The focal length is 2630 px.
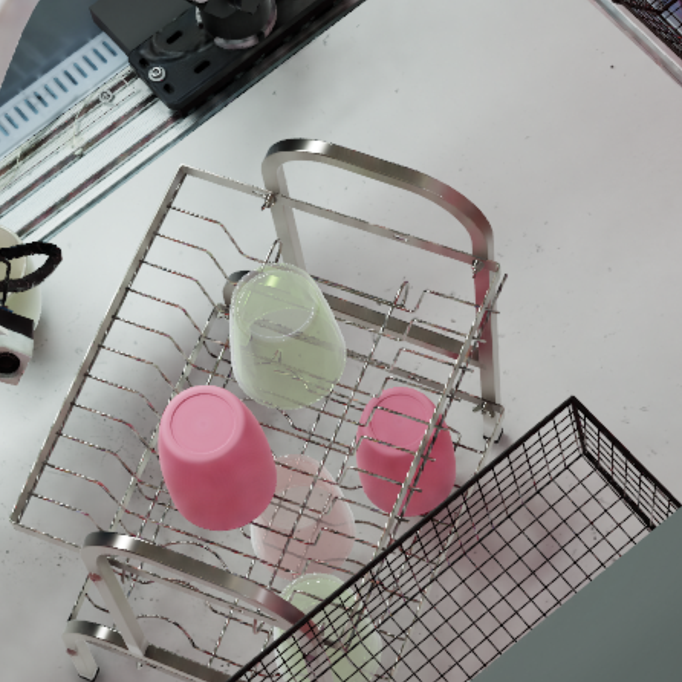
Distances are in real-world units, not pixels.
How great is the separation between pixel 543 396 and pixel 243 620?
306mm

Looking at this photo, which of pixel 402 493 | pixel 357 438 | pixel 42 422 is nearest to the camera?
pixel 402 493

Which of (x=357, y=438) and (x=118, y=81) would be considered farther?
(x=118, y=81)

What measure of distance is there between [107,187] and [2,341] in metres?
0.397

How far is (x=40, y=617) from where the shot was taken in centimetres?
211.0

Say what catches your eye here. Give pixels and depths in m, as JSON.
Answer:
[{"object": "pink cup", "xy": [222, 442], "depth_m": 1.745}, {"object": "silver dish rack", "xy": [357, 315], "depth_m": 2.029}, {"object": "clear green cup", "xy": [295, 360], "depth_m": 1.808}]

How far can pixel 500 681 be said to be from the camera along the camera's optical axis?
1136 millimetres

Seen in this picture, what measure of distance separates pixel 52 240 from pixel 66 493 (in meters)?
0.233

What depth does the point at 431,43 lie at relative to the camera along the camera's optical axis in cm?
230.0

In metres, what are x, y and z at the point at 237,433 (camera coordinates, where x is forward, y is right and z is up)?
(1.746, -0.069, -0.061)

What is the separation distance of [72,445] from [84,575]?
0.377 feet

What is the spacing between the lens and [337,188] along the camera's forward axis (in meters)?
2.248

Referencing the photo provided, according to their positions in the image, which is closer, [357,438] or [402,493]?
[402,493]

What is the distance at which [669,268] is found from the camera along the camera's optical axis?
2190 mm

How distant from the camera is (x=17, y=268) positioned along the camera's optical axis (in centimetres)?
220.4

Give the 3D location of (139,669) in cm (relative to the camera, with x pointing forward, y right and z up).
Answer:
(204.7, -15.7, -25.5)

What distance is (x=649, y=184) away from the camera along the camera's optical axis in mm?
2224

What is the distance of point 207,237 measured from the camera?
2.240 meters
